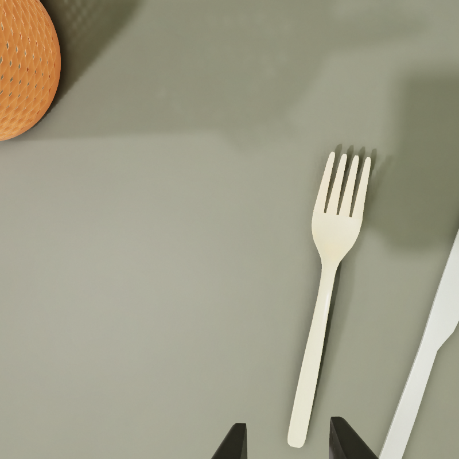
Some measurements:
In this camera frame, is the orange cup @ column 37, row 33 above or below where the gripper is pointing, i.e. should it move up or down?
up
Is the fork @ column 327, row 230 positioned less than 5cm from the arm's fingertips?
no
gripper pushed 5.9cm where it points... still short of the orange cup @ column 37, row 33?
yes
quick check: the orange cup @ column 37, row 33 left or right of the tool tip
left
